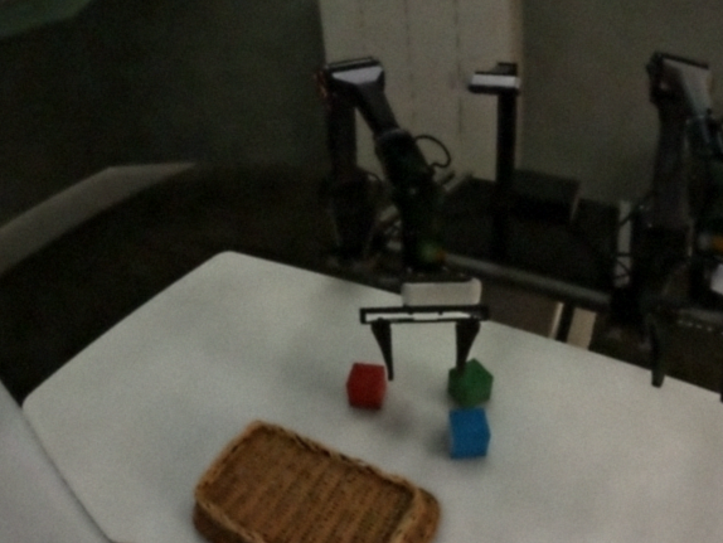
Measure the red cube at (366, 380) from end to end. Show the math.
Physical size: about 6.7 cm
Edges: (364, 407), (368, 364)
Size in the image = sqrt((368 - 364)^2 + (407 - 364)^2) = 43 px
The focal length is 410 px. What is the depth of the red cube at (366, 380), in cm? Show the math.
Depth = focal length * physical size / size in the image = 410 * 6.7 / 43 = 63.9 cm
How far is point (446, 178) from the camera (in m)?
1.315
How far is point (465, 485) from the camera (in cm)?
50.3
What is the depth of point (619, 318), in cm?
61.5
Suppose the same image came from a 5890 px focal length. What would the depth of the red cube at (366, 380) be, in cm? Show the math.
Depth = focal length * physical size / size in the image = 5890 * 6.7 / 43 = 917.7 cm
